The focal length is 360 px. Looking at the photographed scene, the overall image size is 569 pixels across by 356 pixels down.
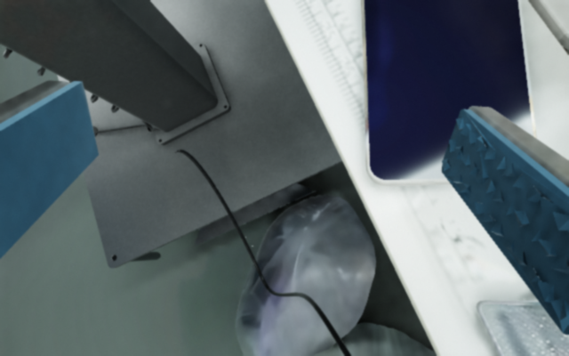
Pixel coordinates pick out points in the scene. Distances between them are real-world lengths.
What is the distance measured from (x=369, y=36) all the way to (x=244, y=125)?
0.565 metres

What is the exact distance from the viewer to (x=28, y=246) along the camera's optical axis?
3.829 ft

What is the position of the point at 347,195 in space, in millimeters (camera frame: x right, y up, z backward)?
(165, -46, -954)

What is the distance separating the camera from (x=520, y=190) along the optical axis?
0.224 ft

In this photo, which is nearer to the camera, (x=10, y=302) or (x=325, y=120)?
(x=325, y=120)

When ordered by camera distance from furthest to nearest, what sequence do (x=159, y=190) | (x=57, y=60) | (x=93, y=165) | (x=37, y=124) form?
(x=93, y=165)
(x=159, y=190)
(x=57, y=60)
(x=37, y=124)

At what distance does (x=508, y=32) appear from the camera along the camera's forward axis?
175mm

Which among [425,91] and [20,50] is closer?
[425,91]

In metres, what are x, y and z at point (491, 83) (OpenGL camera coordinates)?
(0.098, 0.045, -0.173)

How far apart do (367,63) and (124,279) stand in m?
1.077

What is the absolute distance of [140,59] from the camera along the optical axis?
1.772 ft

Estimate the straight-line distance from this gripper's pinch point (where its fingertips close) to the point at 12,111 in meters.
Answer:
0.055

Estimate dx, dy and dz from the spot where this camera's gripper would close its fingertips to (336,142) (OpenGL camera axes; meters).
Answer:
(0.031, 0.007, -0.102)

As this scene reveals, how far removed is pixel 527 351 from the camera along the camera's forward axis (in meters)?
0.153

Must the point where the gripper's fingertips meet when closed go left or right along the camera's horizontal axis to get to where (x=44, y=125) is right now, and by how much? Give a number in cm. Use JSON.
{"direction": "left", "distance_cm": 4.6}

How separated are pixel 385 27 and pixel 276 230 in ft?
2.127

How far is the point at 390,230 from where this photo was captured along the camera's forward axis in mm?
181

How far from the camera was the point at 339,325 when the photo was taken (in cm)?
70.4

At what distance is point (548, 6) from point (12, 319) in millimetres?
1469

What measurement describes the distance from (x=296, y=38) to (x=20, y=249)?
132.6cm

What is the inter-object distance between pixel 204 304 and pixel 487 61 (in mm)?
967

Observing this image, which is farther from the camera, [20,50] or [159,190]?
[159,190]

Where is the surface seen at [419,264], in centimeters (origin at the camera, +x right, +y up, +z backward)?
(6.5, -4.2, -17.5)

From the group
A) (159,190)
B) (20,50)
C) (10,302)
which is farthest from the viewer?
(10,302)

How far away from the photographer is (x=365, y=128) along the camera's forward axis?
184 millimetres

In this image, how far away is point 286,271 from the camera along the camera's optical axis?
755mm

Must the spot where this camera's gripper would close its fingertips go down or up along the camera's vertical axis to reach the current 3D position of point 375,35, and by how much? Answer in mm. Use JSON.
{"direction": "up", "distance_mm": 63}
